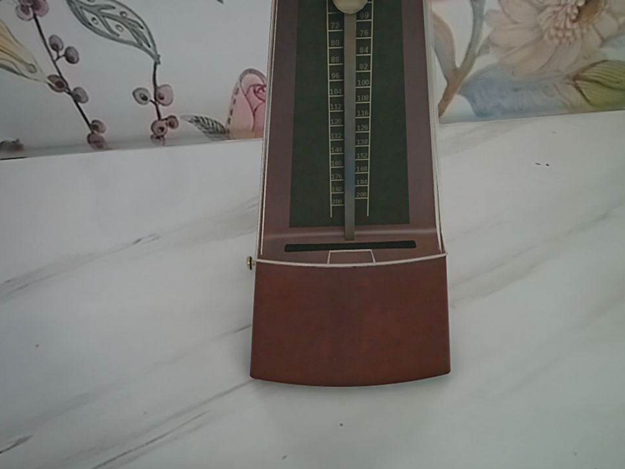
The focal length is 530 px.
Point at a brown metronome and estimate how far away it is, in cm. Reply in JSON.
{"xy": [390, 325], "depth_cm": 22.2}
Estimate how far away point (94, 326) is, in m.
0.28
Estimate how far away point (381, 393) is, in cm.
24.2
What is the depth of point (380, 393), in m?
0.24
